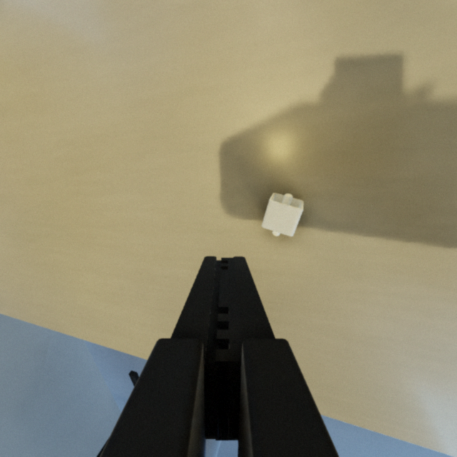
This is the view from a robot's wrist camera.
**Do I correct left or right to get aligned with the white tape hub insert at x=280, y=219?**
Should be right.

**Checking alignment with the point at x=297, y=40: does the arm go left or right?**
Pretty sure it's right.

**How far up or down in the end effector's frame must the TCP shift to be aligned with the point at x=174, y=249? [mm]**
The up/down offset of the point at x=174, y=249 from the tool axis, in the end effector's frame, is 28 millimeters down.

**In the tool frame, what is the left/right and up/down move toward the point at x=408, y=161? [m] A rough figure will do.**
Move the gripper 0.09 meters right and 0.04 meters up.

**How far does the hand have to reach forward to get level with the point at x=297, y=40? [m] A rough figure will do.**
Still 0.06 meters.

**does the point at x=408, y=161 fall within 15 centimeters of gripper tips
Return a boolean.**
True

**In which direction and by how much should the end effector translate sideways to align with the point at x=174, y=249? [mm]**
Best guess: 42 millimeters left.

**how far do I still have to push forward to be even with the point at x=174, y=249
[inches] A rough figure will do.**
The point at x=174, y=249 is 4 inches ahead.

